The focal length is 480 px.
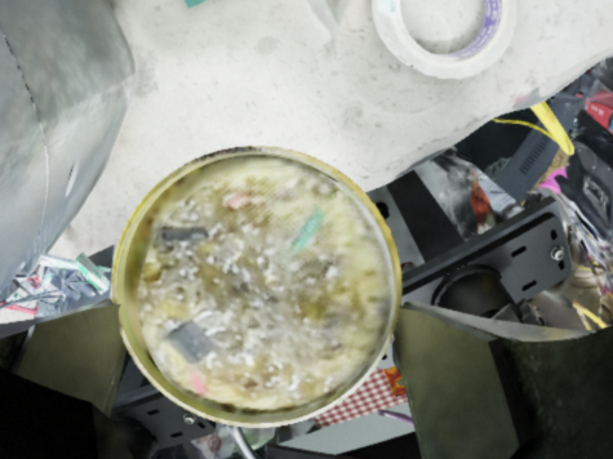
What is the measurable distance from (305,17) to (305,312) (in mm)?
250

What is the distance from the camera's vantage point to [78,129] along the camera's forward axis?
0.21 meters

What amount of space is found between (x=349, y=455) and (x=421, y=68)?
38.00 inches

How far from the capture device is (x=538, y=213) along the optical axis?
0.37m

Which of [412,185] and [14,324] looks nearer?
[14,324]

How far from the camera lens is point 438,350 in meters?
0.10

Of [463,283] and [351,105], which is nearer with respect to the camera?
[351,105]

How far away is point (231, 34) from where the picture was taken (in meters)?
0.31

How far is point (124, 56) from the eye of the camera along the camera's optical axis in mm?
291

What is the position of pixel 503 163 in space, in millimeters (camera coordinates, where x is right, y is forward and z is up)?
(413, 926, 133)

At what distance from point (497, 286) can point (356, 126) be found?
16.7 centimetres

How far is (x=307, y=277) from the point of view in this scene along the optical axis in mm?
128

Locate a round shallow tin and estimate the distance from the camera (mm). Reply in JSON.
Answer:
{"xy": [220, 286], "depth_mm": 130}

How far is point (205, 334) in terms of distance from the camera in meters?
0.13

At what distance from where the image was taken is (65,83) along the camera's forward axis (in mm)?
200

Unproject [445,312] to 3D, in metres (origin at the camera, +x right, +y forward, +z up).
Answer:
(0.033, 0.107, -0.019)

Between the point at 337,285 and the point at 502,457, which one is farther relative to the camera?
the point at 337,285

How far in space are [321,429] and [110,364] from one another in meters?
1.92
